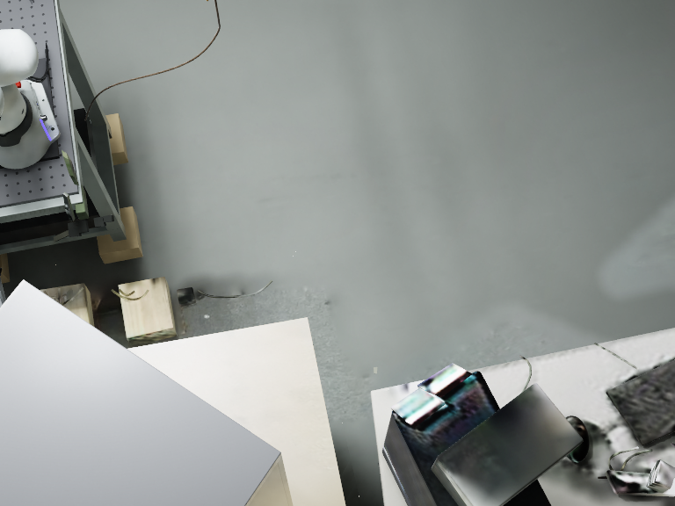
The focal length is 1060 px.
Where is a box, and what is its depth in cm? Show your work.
Position in the image: (496, 451)
Edges: (450, 496), (560, 411)
Apparent span = sqrt((560 - 450)^2 + (496 - 411)^2) = 139 px
True span ≈ 24.4 cm
Distance from the camera = focal length * true span / apparent span = 1060 * 24.4 / 139 = 186.1 cm
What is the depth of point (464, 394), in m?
1.99
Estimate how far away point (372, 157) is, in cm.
342.6
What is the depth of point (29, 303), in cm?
159.5
